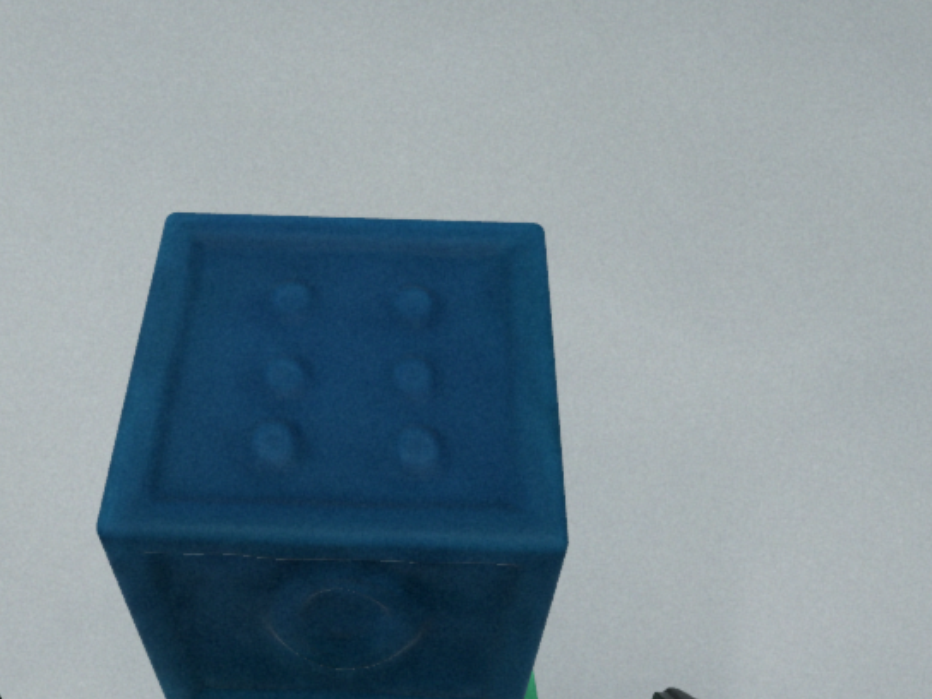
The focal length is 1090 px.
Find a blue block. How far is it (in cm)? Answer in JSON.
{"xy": [290, 367], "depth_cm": 13.8}
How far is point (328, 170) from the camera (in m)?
0.48
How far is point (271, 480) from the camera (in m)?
0.13
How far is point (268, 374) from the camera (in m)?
0.14
